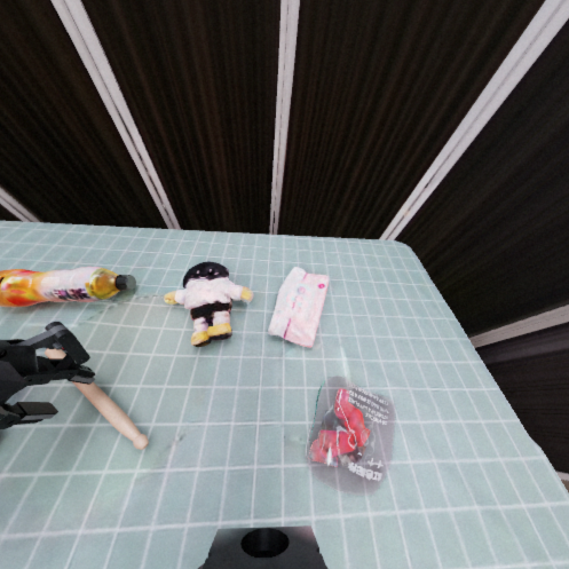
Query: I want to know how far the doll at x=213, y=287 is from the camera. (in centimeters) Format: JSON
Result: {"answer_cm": 36.0}
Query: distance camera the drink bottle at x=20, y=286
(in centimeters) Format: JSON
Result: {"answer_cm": 31.5}
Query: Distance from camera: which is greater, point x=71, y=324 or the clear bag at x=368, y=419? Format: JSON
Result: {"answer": "point x=71, y=324"}
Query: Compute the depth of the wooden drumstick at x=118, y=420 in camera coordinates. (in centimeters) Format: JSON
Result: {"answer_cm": 25.9}
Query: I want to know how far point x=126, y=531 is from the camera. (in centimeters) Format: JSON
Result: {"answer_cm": 21.7}
